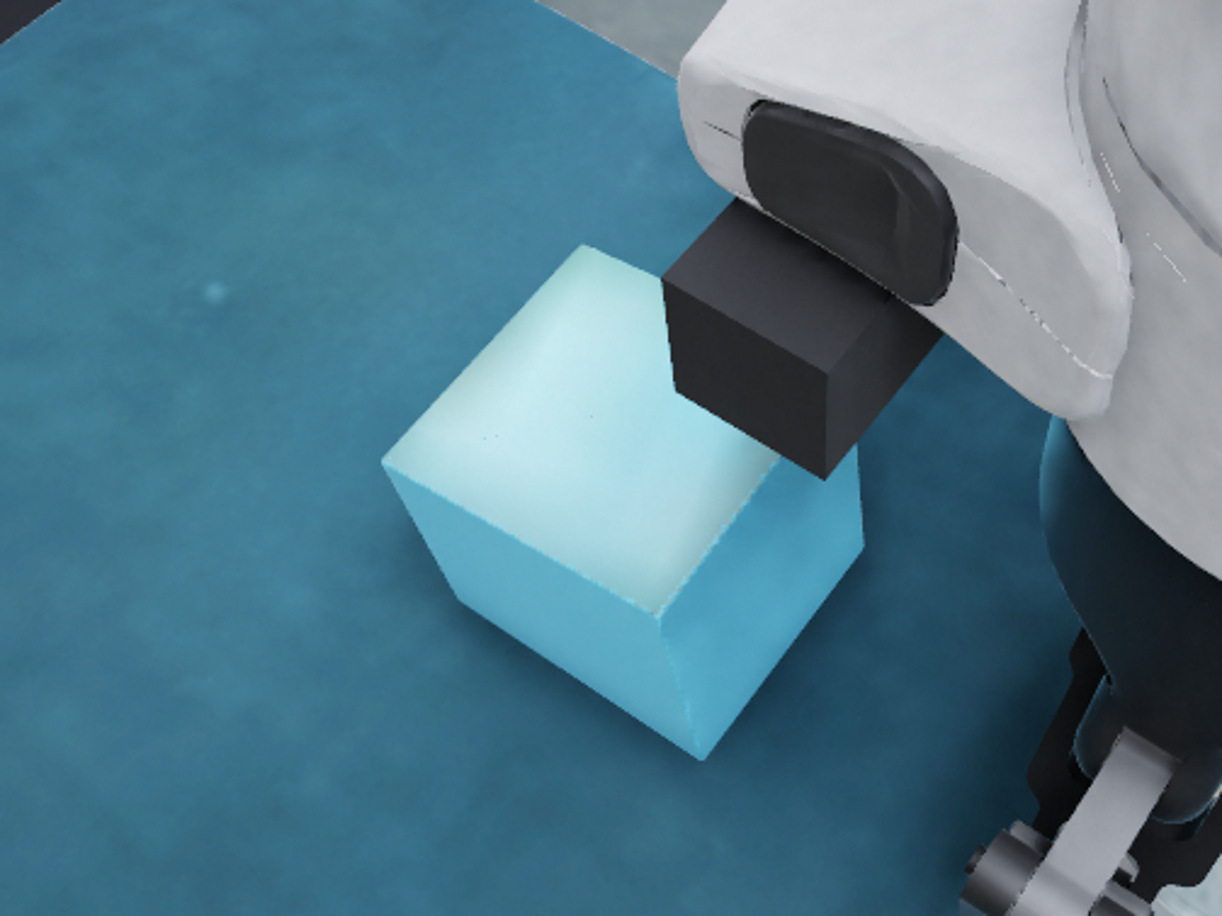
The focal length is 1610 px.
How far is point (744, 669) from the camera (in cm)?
35.8
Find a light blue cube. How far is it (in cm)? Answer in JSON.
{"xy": [683, 518], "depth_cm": 31.4}
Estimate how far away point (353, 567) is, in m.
0.389
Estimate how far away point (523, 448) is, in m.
0.324
